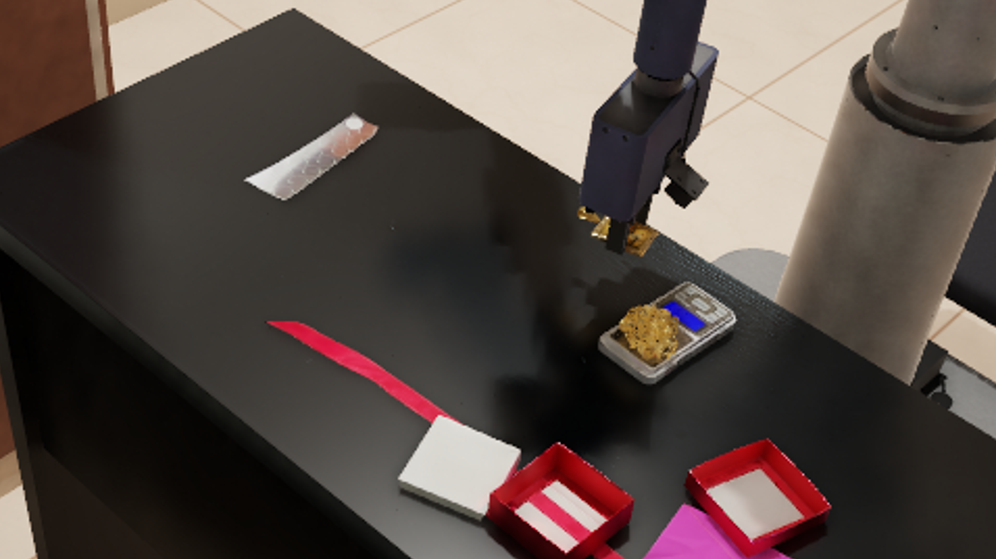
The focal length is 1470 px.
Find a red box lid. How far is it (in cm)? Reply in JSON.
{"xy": [736, 495], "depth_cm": 113.8}
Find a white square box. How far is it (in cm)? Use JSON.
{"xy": [457, 466], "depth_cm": 112.6}
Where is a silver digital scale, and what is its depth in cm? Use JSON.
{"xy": [703, 309], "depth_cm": 126.4}
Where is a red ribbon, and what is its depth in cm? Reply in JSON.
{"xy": [374, 372], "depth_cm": 120.3}
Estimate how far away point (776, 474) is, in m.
1.157
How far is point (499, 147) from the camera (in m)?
1.438
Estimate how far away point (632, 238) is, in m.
1.260
